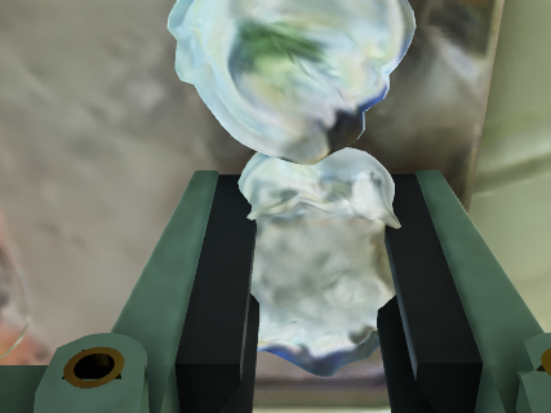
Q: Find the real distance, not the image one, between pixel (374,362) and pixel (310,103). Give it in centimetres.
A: That's roughly 7.4 centimetres.
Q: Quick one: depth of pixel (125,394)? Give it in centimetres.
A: It's roughly 6.5 centimetres from the lens.
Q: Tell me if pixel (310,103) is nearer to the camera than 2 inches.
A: no
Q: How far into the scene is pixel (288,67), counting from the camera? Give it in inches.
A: 3.4 inches or so.
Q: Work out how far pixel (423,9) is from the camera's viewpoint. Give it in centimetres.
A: Pixel (423,9) sits about 10.7 centimetres away.
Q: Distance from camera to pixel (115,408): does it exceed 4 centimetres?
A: yes
